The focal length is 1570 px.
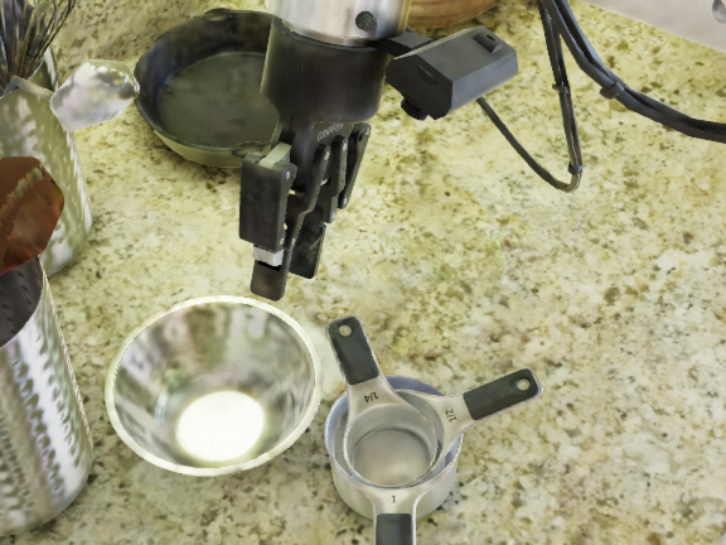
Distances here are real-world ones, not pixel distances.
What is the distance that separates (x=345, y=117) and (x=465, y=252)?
224 millimetres

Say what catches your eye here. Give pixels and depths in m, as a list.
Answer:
- silver utensil (93, 78): 0.923 m
- bowl (194, 361): 1.058 m
- reddish-brown utensil (1, 199): 0.902 m
- small metal measuring cup (372, 433): 1.016 m
- whisk (14, 67): 0.988 m

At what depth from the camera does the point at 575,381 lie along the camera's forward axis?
41.76 inches

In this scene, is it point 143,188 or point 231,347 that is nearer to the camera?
point 231,347

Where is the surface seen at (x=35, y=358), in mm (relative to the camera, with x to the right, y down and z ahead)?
(-187, 49, 894)

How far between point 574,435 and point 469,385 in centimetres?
7.9

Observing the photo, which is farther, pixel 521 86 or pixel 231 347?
pixel 521 86

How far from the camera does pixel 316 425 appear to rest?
3.422 ft

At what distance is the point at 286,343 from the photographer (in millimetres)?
1035

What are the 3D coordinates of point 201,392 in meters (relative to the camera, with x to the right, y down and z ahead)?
(-0.110, 0.081, 1.059)

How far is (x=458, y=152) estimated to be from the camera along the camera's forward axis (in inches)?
47.14

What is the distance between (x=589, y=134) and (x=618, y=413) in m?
0.26

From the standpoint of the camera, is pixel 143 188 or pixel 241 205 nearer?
pixel 241 205

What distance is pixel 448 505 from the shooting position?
1.00m

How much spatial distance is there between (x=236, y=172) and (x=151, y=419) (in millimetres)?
237

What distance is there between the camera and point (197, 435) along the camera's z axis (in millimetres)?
1038

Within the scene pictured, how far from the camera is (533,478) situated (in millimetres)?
1014

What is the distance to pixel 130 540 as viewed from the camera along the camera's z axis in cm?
99.1
